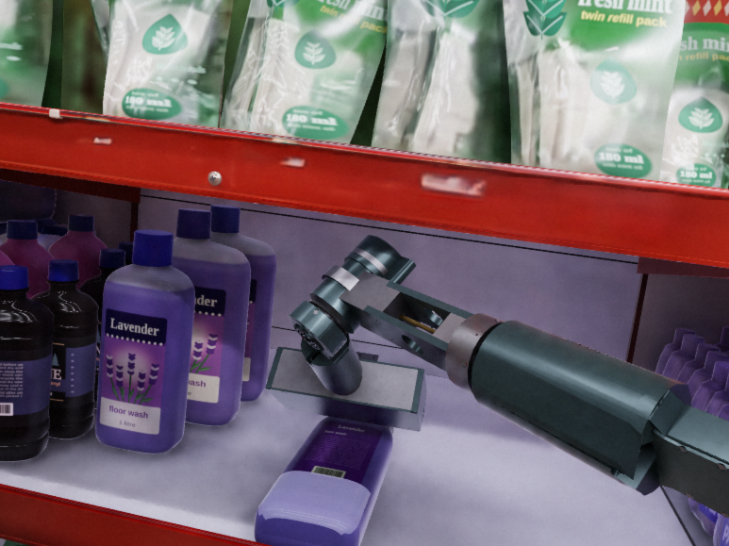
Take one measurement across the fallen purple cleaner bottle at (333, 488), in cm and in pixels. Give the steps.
True size ~ 9.0 cm
Edge pixels: (284, 471), (375, 503)
Size in pixels = sqrt((375 - 284)**2 + (503 - 471)**2) = 96 px
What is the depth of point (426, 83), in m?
0.425
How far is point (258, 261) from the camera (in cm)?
70.1
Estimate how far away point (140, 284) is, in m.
0.555
